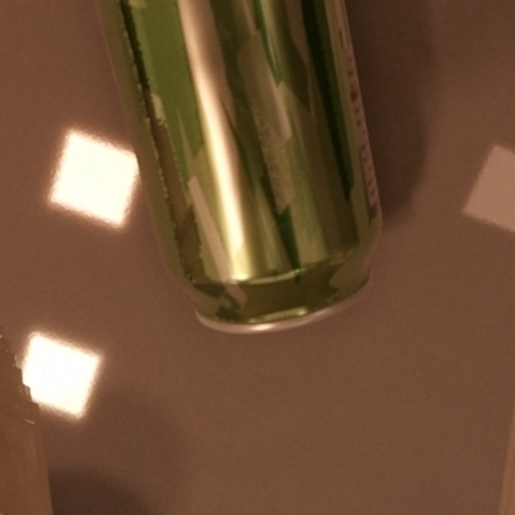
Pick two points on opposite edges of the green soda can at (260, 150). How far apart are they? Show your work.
Physical size ≈ 6.3 cm
Endpoints: (139, 172), (366, 132)
Apparent size = √((366 - 139)² + (172 - 132)²) = 230 px
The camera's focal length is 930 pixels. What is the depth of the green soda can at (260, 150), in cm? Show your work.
Depth = focal length · physical size / apparent size = 930 · 6.3 / 230 = 25.5 cm
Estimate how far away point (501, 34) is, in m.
0.28
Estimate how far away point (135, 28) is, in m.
0.23
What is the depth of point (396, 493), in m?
0.34
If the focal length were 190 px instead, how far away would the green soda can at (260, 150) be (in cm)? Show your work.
Depth = focal length · physical size / apparent size = 190 · 6.3 / 230 = 5.2 cm
